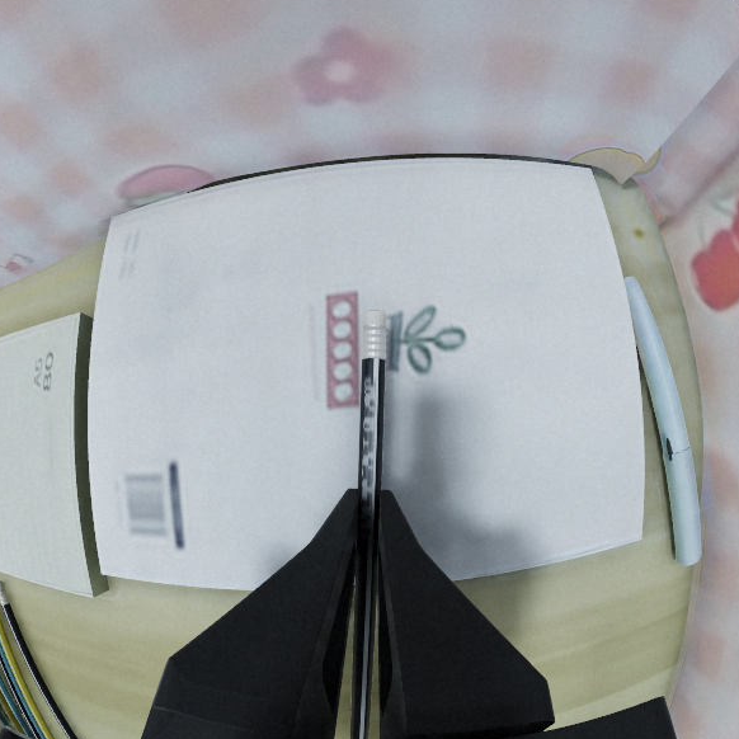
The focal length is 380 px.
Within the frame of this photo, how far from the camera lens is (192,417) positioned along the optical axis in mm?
135

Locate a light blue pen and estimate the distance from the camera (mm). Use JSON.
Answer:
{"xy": [679, 439], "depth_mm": 128}

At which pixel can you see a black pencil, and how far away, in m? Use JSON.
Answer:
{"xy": [23, 652], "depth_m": 0.116}

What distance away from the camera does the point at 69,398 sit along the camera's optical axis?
136mm

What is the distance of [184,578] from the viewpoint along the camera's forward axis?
123mm

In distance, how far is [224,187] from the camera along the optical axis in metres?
0.15

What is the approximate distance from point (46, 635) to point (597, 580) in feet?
1.00

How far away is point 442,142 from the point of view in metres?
0.16

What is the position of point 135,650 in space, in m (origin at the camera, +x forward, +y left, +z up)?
(0.127, 0.118, -0.139)

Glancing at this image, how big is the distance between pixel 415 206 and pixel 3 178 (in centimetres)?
19.9

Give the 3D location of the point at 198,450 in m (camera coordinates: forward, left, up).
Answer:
(0.133, 0.065, -0.030)

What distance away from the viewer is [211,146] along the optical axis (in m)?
0.13

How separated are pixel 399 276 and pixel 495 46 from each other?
9.6 cm

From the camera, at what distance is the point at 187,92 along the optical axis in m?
0.09

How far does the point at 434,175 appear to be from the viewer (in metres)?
0.15

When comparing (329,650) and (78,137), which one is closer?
(329,650)

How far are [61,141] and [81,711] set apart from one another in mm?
309

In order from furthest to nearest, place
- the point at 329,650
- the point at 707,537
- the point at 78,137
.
the point at 707,537
the point at 78,137
the point at 329,650
